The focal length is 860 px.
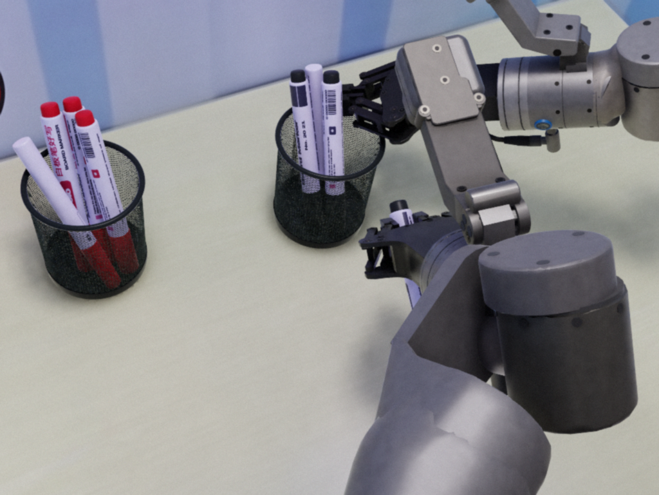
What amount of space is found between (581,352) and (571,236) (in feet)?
0.183

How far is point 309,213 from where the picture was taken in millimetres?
727

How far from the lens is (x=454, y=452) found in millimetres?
314

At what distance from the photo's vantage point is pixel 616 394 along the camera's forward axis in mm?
363

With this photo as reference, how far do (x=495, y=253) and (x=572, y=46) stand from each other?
0.301 m

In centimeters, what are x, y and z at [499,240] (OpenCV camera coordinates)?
(8.4, -0.4, 42.2)

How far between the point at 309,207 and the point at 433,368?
387mm

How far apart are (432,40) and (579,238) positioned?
0.512 feet

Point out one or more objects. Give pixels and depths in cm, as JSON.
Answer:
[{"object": "black mesh pen holder", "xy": [72, 285], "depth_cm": 71.4}, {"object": "white marker", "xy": [298, 98], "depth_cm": 70.4}]

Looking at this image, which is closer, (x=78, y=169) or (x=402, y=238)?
(x=402, y=238)

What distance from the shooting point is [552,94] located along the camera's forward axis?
0.644 metres

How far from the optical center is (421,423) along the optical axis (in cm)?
32.4

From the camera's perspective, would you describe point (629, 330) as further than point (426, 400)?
Yes

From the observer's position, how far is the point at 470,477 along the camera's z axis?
12.18 inches

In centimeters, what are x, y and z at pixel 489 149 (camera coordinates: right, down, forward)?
(8.5, -5.2, 45.6)

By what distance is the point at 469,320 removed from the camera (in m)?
0.399

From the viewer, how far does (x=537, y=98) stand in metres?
0.649

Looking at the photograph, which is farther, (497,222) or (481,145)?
(481,145)
